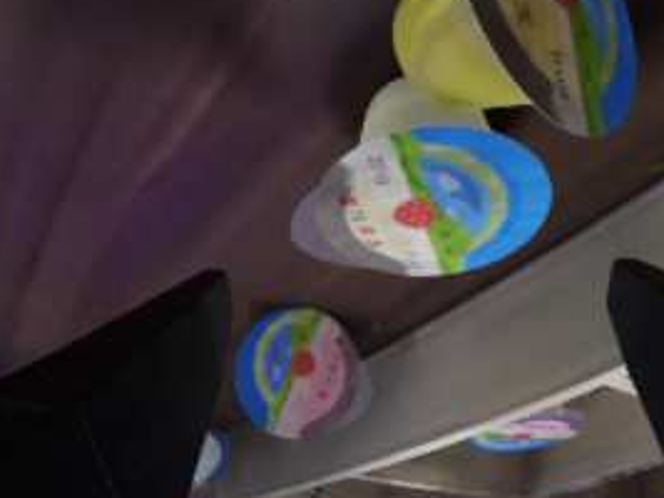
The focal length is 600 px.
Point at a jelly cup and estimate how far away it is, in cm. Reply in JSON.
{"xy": [446, 183], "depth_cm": 11.5}
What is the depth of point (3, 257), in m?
0.194
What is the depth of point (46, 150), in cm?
15.0
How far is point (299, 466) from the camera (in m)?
0.272
